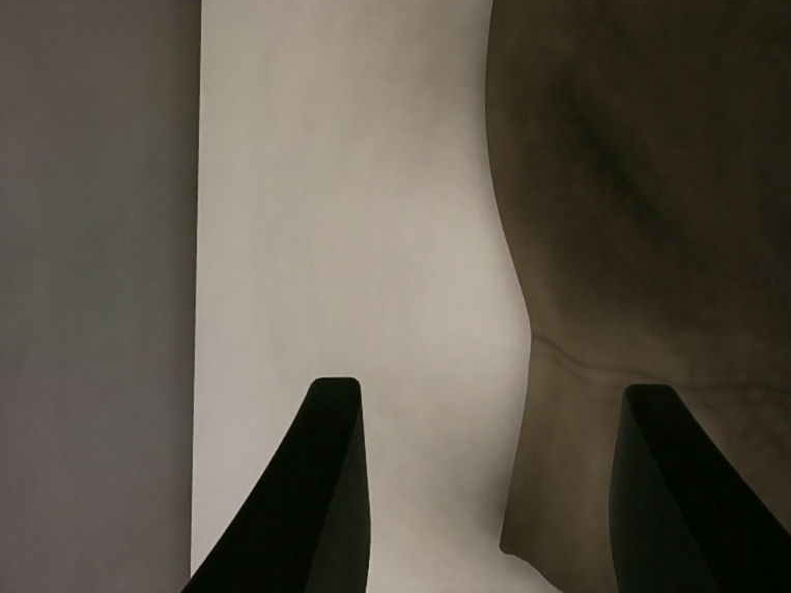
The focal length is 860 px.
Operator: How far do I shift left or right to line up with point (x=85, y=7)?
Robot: 7.4 centimeters left
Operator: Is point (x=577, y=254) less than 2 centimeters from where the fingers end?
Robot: no
